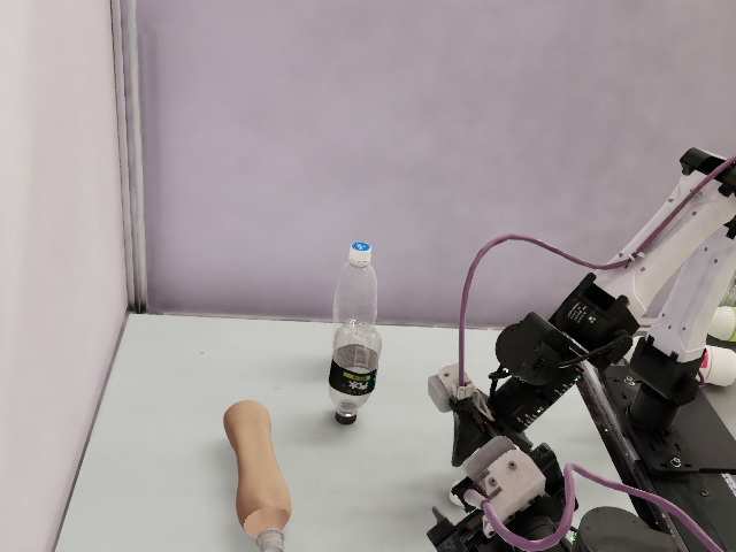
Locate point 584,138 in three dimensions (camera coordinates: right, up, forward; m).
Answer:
(0.343, 0.217, 1.248)

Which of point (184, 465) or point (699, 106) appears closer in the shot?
point (184, 465)

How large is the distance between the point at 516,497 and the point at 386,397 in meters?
0.573

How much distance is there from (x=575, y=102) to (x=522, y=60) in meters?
0.113

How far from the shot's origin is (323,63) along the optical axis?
45.12 inches

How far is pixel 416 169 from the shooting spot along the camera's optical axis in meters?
1.248

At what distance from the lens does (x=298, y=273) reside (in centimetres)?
132.9

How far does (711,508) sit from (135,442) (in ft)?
2.502

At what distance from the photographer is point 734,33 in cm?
118.2

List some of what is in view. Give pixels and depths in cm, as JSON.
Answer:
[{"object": "clear bottle", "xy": [360, 340], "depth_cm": 101.1}]

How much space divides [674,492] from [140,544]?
2.262 feet

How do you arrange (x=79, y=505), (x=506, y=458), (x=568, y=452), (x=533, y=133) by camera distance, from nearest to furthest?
(x=506, y=458) → (x=79, y=505) → (x=568, y=452) → (x=533, y=133)

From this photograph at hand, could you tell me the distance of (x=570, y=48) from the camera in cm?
117.0

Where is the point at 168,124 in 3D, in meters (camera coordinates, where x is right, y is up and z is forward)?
(-0.296, 0.225, 1.173)

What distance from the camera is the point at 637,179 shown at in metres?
1.296

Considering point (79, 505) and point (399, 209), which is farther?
point (399, 209)

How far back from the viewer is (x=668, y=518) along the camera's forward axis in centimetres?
102.3

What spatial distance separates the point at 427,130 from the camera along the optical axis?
1.215m
